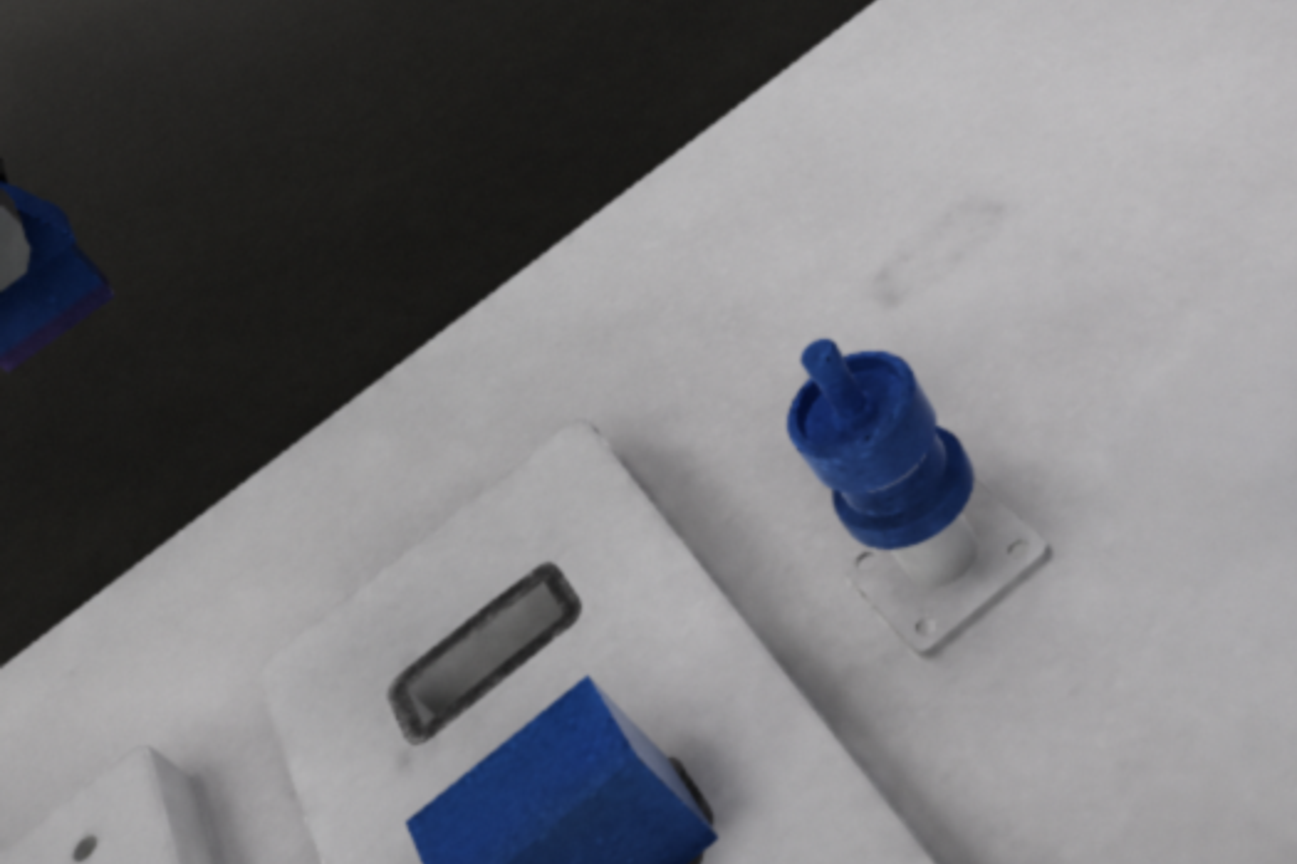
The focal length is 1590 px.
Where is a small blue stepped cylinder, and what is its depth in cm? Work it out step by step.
Location: (837, 417)
Edge pixels: (817, 477), (930, 401)
Span in the image = √((930 - 817)² + (477 - 401)²) = 136 px
True span ≈ 1.3 cm
Distance from the camera = focal length × true span / span in the image = 1590 × 1.3 / 136 = 15.2 cm
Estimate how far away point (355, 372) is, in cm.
25.7
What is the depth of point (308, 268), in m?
0.288
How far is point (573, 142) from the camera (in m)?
0.277
